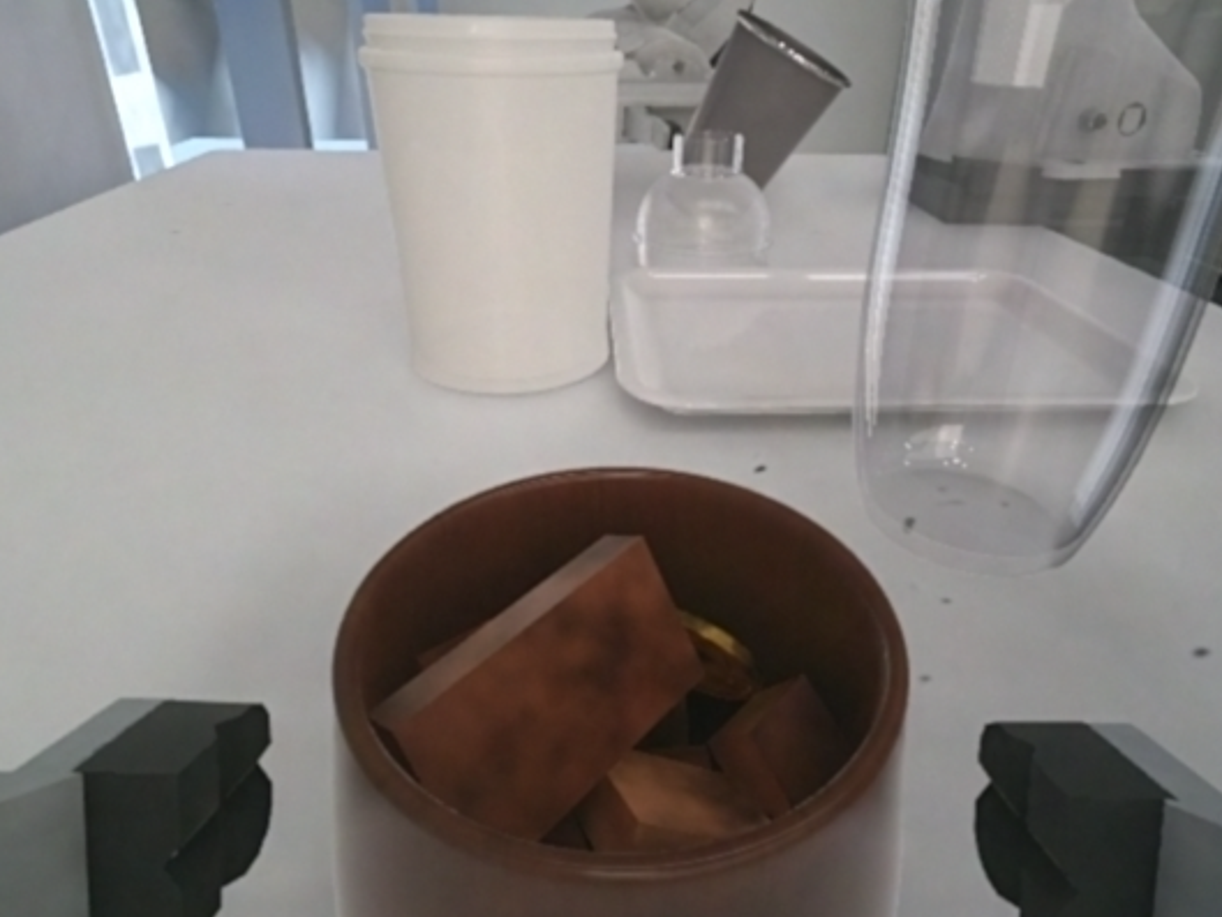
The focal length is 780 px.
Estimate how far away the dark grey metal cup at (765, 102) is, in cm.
50.8
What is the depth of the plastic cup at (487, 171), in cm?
28.7
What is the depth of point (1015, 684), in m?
0.191
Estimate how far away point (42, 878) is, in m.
0.066
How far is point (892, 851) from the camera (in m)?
0.085
